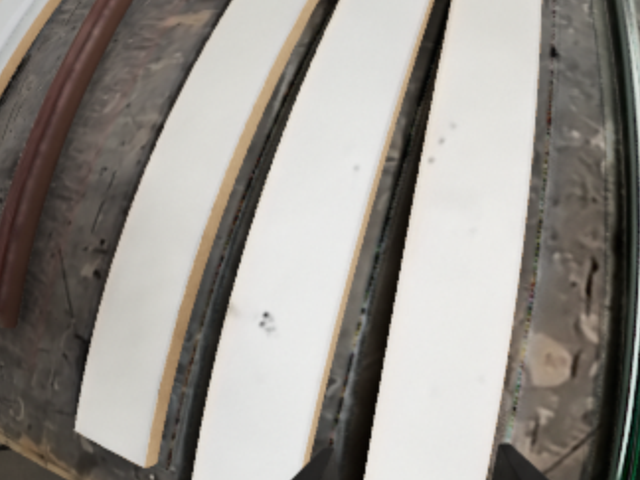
(1) how about the surface at (627, 117), is it farther than 10 centimeters from the camera
Yes or no?
Solution: yes
(2) Need depth of the surface at (380, 2) from the camera. Answer in cm. Digits only.
Solution: 28.8
(3) How far away does the long white strip seen at (271, 291) sit from the point where this was shot? Answer in cm. Digits only.
Solution: 24.4
(4) Based on this photo, what's the distance between the surface at (627, 117) and the long thin strip seen at (623, 72)? Answer in cm. Digits only.
Solution: 3.8
(5) Check whether the distance from the camera to the long thin strip seen at (623, 72) is below 33 centimeters. Yes or no?
Solution: yes
(6) What's the depth of the surface at (437, 210) in this frame? Answer in cm. Digits only.
Solution: 23.6
(7) is the camera less than 40 centimeters away from the surface at (121, 409)
Yes or no?
Solution: yes
